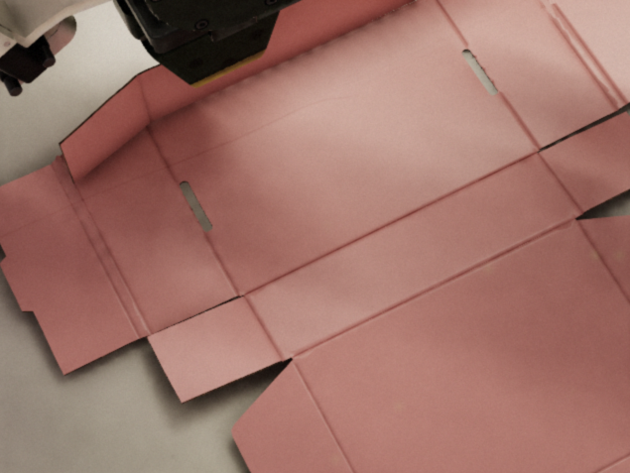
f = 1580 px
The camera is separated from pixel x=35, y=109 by 72.6 centimeters.
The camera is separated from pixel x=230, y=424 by 65.4 centimeters.
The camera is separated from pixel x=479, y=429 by 64.5 centimeters.
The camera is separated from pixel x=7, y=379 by 66.7 centimeters.
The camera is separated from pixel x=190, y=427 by 65.4 centimeters.
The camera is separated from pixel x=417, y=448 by 64.2 centimeters.
